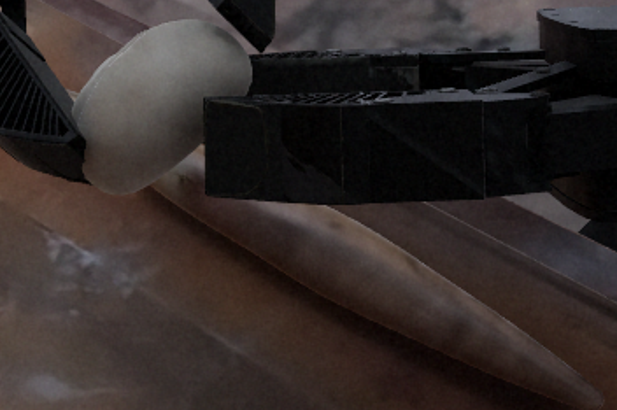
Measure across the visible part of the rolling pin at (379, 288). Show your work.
Actual size ≈ 3.0 cm
Endpoints: (363, 316), (402, 250)
Apparent size = √((402 − 363)² + (316 − 250)²) = 77 px
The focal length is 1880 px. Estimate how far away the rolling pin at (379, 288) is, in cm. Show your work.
Depth = focal length × actual size / apparent size = 1880 × 3.0 / 77 = 73.2 cm
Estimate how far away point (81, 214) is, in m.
0.818
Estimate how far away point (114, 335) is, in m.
0.757
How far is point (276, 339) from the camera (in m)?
0.745
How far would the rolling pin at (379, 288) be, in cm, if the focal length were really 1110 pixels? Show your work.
Depth = focal length × actual size / apparent size = 1110 × 3.0 / 77 = 43.2 cm
